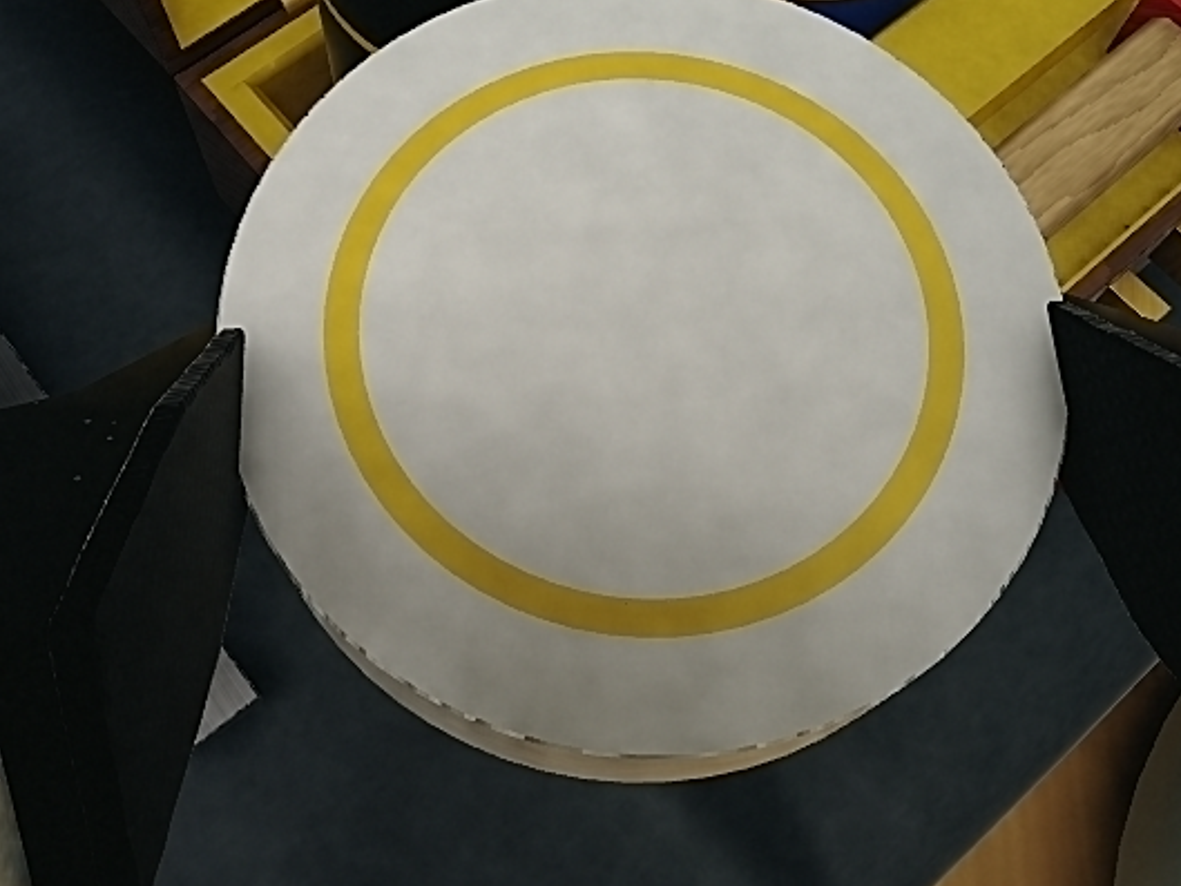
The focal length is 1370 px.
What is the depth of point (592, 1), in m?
0.129
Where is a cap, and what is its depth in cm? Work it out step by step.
Pixel: (621, 376)
Opposite edges: (301, 594), (984, 139)
Span in pixels = sqrt((984 - 301)**2 + (594 - 139)**2) = 821 px
True span ~ 7.1 cm
Distance from the camera = focal length * true span / span in pixels = 1370 * 7.1 / 821 = 11.8 cm
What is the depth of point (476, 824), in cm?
26.3
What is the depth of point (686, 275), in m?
0.117
